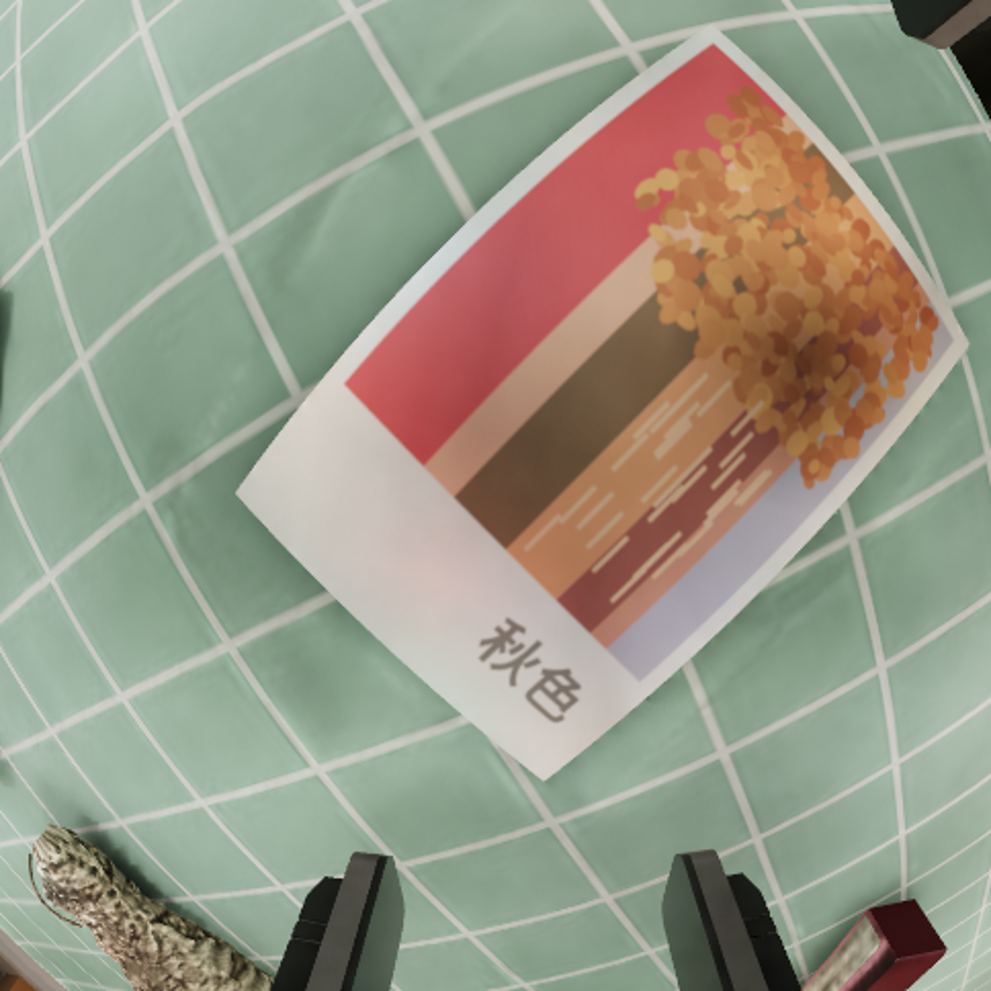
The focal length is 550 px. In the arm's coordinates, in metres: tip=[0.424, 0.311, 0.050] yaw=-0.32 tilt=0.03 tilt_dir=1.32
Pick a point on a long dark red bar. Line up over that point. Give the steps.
Long dark red bar: at (893, 957)
Where the gripper would land: (532, 776)
Offset right in the image ≈ 0.125 m
Offset up in the image ≈ -0.086 m
Image right, in the arm's axes = (cos(yaw), sin(yaw)) = (cos(-0.32), sin(-0.32)) = (0.949, -0.315)
Image up, in the arm's axes = (-sin(yaw), cos(yaw)) = (0.315, 0.949)
Move = offset right × image right + offset up × image up = 0.125 × (0.949, -0.315) + (-0.086) × (0.315, 0.949) = (0.092, -0.121) m
Goal = tip + move = (0.424, 0.311) + (0.092, -0.121) = (0.516, 0.190) m
Length of the move = √(0.092² + (-0.121)²) = 0.152 m
Lined up already (within 0.02 m)? 0.152 ≥ 0.02, so no
